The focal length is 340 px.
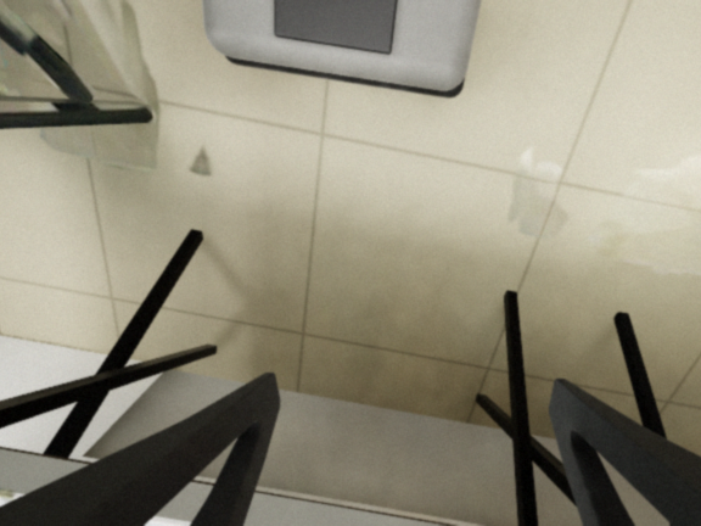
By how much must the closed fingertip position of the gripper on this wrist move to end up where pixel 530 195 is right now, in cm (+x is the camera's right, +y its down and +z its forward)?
(43.8, -21.3, 70.0)

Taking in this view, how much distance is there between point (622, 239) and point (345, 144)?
2.497 feet

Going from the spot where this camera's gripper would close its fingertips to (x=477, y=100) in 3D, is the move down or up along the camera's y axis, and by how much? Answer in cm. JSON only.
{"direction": "up", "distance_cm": 41.6}

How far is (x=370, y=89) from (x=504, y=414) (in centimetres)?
90.6

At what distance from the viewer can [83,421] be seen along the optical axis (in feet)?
2.401

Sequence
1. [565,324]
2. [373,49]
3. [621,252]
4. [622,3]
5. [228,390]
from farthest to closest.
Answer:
[228,390]
[565,324]
[621,252]
[622,3]
[373,49]

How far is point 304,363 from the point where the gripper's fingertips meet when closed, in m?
1.089

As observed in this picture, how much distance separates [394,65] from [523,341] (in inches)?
32.99

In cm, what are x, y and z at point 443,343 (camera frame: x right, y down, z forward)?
(29.6, 25.2, 102.9)

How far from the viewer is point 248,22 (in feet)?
1.964

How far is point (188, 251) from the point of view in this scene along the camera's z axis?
0.962m

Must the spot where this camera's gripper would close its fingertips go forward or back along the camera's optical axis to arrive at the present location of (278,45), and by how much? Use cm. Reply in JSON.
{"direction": "forward", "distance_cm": 49.7}

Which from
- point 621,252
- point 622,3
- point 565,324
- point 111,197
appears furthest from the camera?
point 111,197

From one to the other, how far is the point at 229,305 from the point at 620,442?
111.8cm

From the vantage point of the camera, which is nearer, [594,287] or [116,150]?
[594,287]

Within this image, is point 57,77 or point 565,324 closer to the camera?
point 57,77

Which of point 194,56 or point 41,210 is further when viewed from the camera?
point 41,210

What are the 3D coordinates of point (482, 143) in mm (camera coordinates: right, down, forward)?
(322, -289, 783)

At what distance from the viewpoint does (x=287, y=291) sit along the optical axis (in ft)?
3.430

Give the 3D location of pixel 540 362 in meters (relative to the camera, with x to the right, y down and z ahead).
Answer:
(0.602, 0.312, 0.997)

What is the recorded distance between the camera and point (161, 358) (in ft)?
3.017

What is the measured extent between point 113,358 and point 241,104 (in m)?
0.633

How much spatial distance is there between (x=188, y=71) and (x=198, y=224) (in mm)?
377

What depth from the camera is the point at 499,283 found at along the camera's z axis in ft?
3.009

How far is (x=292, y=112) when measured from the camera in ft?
2.751

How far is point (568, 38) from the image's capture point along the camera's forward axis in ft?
2.199

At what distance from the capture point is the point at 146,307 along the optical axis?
866 mm
